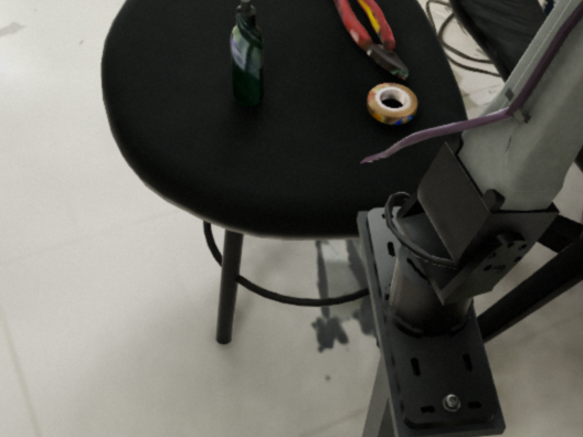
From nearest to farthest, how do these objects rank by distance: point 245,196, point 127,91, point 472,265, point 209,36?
point 472,265
point 245,196
point 127,91
point 209,36

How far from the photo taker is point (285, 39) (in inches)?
34.68

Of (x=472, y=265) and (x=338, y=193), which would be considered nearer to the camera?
(x=472, y=265)

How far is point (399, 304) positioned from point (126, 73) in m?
0.391

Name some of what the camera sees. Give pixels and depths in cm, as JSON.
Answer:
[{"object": "beige tape roll", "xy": [374, 98], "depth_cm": 80.4}, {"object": "small dark bottle", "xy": [243, 48], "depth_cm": 75.8}]

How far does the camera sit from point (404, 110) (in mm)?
795

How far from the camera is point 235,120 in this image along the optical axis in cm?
79.7

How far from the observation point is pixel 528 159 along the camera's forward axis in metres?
0.480

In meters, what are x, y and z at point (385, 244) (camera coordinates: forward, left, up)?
(0.663, -0.078, -0.021)

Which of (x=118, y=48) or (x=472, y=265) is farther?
(x=118, y=48)

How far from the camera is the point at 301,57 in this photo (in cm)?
86.3

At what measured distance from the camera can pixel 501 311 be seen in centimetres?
101.7

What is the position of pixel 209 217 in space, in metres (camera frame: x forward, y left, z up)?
(0.758, 0.074, 0.000)

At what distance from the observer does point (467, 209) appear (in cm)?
51.4

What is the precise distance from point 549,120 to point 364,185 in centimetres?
29.6

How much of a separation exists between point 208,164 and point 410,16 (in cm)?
31.3

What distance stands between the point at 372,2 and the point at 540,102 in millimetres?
468

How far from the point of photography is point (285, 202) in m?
0.731
